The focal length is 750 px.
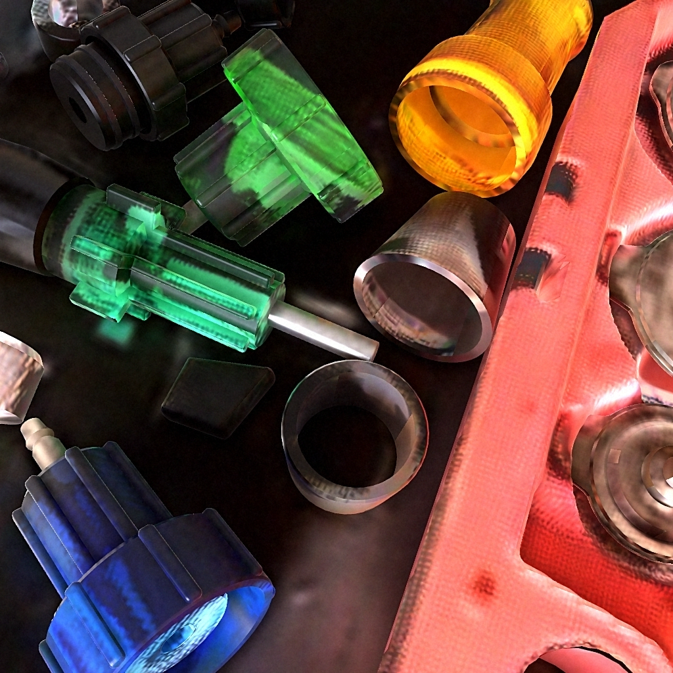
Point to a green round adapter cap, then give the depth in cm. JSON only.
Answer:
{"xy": [240, 171], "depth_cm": 22.4}

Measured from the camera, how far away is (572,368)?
0.201m

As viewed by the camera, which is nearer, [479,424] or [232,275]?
[479,424]

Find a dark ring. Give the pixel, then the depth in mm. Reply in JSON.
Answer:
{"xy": [399, 418], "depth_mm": 219}

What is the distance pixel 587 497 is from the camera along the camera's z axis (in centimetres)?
19.6

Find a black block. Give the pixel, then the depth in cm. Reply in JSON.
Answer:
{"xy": [197, 392], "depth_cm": 22.1}

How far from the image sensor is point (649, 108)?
0.831ft

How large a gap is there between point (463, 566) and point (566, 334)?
6.5 cm

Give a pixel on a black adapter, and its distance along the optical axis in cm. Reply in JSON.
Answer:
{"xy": [131, 94], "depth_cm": 23.9}

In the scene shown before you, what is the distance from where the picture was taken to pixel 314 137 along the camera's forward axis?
0.211 metres

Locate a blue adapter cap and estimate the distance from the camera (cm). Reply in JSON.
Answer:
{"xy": [192, 566], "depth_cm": 16.8}

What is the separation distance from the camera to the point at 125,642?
158 mm

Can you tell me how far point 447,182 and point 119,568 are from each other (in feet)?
0.556

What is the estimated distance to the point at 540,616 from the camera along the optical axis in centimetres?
16.7

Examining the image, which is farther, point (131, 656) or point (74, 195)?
point (74, 195)

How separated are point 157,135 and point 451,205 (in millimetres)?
102

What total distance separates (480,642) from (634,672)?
0.112 ft

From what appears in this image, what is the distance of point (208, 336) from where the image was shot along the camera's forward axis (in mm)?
217

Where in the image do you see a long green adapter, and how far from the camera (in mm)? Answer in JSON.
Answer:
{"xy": [116, 257], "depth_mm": 207}

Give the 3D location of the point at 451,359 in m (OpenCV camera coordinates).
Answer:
(0.036, 0.007, 0.237)

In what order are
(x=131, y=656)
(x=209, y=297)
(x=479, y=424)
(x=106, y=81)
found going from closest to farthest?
(x=131, y=656), (x=479, y=424), (x=209, y=297), (x=106, y=81)

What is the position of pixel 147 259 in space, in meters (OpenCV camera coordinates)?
(-0.054, -0.022, 0.217)

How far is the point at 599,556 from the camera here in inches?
7.57
